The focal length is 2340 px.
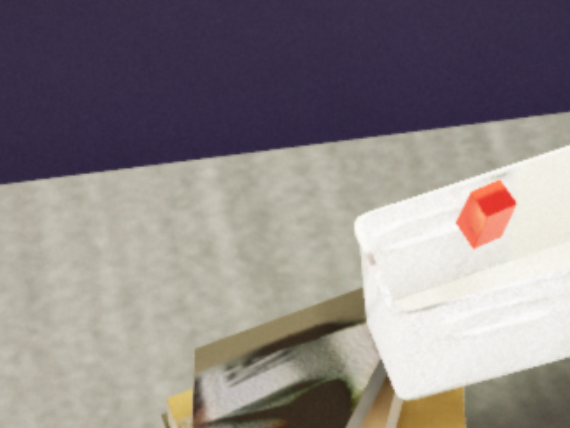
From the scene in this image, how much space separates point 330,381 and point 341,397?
0.03 m

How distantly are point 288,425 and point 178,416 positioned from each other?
21.8 centimetres

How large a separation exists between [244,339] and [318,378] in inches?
3.96

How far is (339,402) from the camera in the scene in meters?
2.52

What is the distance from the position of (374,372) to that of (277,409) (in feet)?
0.39

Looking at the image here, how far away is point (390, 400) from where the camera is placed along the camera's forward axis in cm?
258.2

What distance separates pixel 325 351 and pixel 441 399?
0.607ft

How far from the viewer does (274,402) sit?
8.259ft

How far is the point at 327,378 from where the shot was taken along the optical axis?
8.346 feet

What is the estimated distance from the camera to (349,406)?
8.242ft

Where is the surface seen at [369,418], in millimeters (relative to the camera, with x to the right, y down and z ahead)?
(92, 223, 2563)

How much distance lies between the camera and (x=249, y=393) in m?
2.53

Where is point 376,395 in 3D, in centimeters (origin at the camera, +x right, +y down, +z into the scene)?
(10.1, 20.0, 258.6)

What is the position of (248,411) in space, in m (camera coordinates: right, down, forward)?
(-0.039, 0.212, 2.508)

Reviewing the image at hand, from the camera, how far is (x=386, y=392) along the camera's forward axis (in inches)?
102.05

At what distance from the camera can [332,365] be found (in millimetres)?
2558

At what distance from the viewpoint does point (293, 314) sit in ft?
8.59
